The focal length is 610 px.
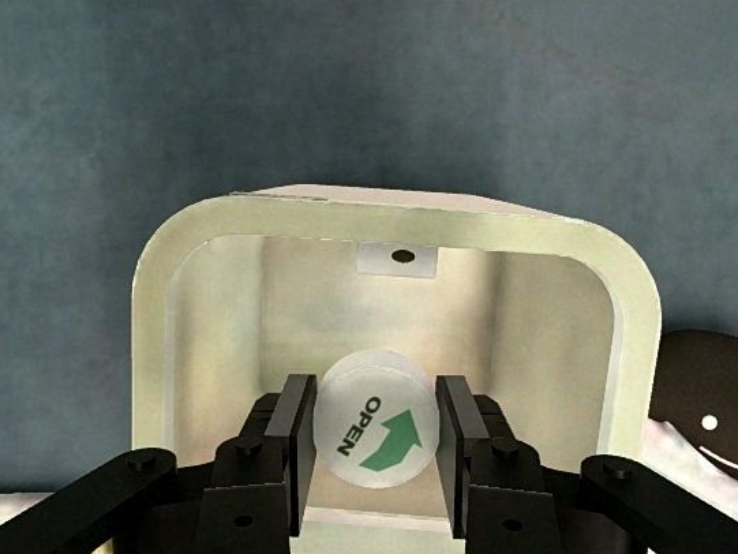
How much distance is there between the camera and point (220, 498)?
0.089 meters

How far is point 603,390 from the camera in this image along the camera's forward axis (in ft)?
0.622

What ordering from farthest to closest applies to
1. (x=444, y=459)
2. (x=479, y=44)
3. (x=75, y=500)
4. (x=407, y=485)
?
(x=479, y=44) → (x=407, y=485) → (x=444, y=459) → (x=75, y=500)

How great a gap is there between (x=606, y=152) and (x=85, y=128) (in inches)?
10.45

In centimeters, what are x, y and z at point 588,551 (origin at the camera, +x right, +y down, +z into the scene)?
(3.7, 4.6, 10.6)

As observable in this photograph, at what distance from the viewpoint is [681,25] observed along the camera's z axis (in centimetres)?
29.8

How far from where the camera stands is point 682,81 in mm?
303

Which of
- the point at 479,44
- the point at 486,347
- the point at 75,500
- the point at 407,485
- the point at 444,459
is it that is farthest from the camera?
the point at 486,347

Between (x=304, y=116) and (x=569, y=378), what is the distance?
0.589ft

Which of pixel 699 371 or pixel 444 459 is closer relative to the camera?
pixel 444 459

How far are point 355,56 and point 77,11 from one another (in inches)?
5.51

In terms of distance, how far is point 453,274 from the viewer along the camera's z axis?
0.320 m

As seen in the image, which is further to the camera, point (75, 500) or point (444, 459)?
point (444, 459)

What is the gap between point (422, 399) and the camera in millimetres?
148

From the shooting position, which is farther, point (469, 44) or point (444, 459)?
point (469, 44)

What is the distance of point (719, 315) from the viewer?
1.072 ft

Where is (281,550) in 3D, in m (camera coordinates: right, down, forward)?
(-0.011, 0.034, 0.078)

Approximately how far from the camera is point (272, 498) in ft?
0.291

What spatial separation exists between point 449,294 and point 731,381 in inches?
5.20

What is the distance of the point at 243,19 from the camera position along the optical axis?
29.8cm

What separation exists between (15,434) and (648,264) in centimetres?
35.8

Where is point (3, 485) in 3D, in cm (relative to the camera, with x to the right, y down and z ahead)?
(-21.0, 11.9, 35.0)

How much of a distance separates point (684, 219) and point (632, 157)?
0.138ft
